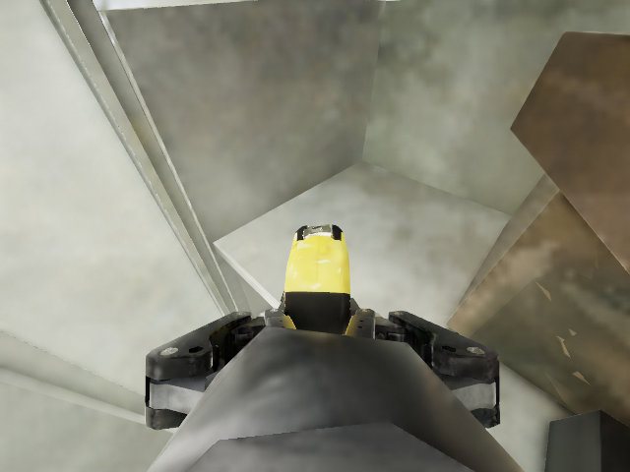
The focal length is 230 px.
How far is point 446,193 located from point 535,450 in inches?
15.90

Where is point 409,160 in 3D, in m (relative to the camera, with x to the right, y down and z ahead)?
(0.208, -0.167, 0.504)

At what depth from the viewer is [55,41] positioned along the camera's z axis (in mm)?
154

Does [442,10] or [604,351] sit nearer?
[604,351]

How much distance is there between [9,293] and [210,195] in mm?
203

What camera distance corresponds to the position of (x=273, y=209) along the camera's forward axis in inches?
16.99

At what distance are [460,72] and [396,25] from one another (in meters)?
0.142

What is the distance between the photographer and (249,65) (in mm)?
281

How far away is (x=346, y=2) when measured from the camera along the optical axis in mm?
337

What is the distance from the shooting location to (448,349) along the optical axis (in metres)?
0.094

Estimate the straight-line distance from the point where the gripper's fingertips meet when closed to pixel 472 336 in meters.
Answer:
0.185

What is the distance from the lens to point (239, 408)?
0.035m

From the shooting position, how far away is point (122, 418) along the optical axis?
10.22 inches

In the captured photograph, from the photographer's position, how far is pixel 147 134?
0.221 metres

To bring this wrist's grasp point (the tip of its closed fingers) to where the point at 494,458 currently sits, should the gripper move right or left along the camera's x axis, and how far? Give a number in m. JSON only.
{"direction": "right", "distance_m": 0.024}

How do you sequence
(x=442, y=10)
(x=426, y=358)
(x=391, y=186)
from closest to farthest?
1. (x=426, y=358)
2. (x=442, y=10)
3. (x=391, y=186)

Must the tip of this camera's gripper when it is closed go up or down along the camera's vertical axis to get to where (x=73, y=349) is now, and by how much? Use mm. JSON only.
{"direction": "down", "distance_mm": 43}

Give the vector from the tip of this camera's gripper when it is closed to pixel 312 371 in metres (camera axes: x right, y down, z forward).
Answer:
(-0.004, -0.037, -0.149)

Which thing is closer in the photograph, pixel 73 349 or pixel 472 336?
pixel 73 349

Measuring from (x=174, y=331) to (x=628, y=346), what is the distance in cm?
45.2

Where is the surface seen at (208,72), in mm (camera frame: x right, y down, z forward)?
(-119, -182, 253)

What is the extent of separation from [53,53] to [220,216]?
0.733 feet

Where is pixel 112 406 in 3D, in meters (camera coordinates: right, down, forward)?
(-0.227, 0.192, 0.255)

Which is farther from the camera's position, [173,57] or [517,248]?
[173,57]

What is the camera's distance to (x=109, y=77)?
0.610 feet

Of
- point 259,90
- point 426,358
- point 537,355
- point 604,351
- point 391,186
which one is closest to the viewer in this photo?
point 426,358

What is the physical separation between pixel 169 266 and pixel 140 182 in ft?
0.365
